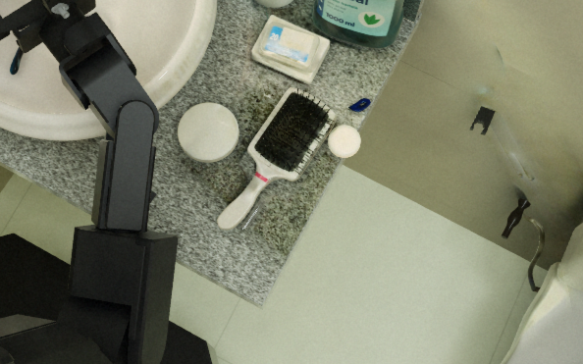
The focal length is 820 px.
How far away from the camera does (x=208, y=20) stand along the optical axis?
3.547 feet

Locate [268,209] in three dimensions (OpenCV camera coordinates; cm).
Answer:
(-3.2, 3.8, 114.2)

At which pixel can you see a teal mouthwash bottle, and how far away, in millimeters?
(360,13), 1123 millimeters

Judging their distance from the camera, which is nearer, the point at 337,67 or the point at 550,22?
the point at 550,22

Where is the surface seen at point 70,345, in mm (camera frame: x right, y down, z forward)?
(-215, 160, 804)

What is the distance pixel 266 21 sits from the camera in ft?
4.01

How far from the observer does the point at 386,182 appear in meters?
2.03

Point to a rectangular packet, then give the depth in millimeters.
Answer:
[286,44], 1168 millimeters

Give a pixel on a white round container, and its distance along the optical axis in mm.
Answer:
(346, 142), 1155 mm

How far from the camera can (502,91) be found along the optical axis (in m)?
1.32

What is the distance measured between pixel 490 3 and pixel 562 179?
1.641ft

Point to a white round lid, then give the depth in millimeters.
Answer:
(207, 133), 1157 millimeters

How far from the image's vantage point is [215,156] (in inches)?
45.23

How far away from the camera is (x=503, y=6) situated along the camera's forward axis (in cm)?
110.2

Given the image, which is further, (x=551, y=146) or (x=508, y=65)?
(x=551, y=146)

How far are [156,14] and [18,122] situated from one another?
10.20 inches

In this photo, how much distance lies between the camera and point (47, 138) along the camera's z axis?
41.44 inches

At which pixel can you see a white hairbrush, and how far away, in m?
[296, 124], 1.156 m

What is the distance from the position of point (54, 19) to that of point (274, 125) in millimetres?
355

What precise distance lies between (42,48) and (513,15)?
2.150 feet

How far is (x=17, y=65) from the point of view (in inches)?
44.65

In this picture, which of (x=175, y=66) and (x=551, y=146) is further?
(x=551, y=146)
